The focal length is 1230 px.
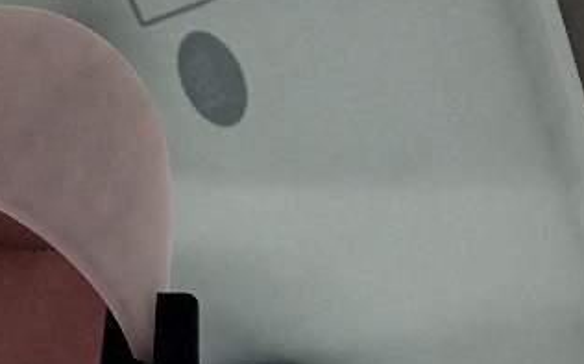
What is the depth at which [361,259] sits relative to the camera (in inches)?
12.07

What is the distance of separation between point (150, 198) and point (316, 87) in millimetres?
94

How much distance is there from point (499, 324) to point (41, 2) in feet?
0.454

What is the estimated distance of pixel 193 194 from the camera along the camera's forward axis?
30.0cm

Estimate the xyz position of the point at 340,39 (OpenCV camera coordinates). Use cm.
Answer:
(1.1, -3.2, 28.1)

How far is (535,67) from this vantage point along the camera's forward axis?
0.919 ft

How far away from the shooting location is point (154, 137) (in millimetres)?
224

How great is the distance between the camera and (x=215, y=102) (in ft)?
0.947

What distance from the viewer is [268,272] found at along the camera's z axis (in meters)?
0.309

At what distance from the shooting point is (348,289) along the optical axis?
0.310 metres

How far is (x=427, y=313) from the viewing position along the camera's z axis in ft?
1.027

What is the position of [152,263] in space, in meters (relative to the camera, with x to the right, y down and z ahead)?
(-0.021, 0.012, 0.187)

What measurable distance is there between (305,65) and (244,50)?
0.014m

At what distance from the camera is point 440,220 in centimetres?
30.1

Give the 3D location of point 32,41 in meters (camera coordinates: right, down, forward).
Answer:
(-0.045, -0.025, 0.213)
